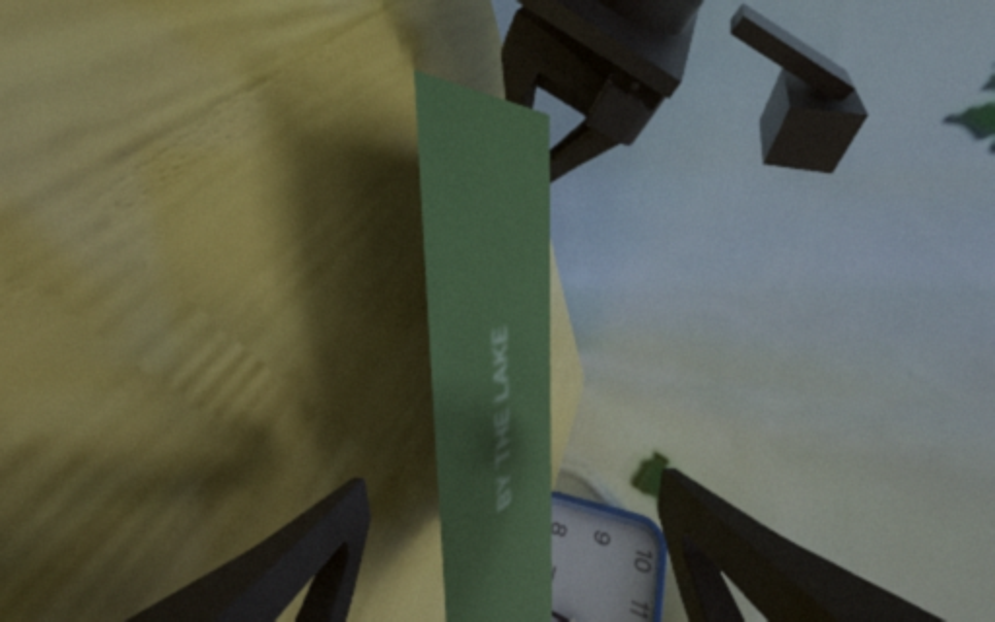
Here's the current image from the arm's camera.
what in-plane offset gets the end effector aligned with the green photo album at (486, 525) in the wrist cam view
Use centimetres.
Left 0.7 cm, down 2.0 cm

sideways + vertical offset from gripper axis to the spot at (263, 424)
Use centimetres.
Left 7.4 cm, up 0.6 cm

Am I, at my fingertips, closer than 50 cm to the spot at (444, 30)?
Yes

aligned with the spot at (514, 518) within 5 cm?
Yes

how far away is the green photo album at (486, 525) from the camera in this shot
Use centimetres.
12.1 cm

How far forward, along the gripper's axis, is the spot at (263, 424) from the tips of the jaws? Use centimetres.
1.9 cm

